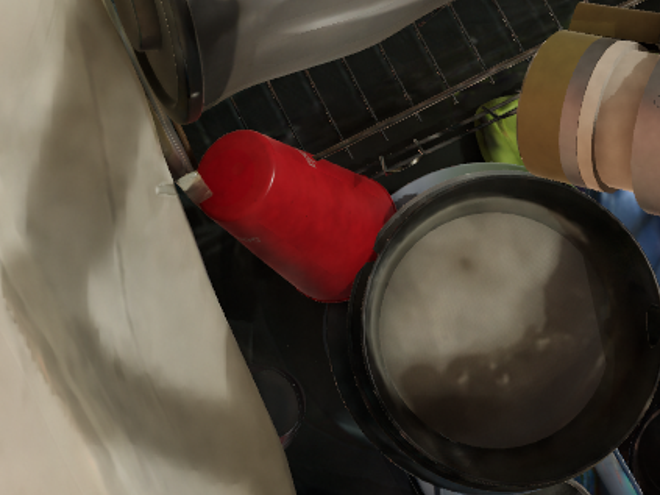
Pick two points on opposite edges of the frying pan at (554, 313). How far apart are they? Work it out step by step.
Physical span ≈ 19.4 cm
Edges: (464, 182), (634, 427)
Apparent span = √((634 - 464)² + (427 - 182)²) = 298 px
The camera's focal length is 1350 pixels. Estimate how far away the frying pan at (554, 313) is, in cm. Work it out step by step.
Depth = focal length × physical span / apparent span = 1350 × 19.4 / 298 = 87.9 cm
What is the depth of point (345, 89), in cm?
104.6
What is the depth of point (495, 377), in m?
0.911
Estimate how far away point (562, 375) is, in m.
0.909
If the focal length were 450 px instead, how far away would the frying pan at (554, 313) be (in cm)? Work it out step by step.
Depth = focal length × physical span / apparent span = 450 × 19.4 / 298 = 29.3 cm
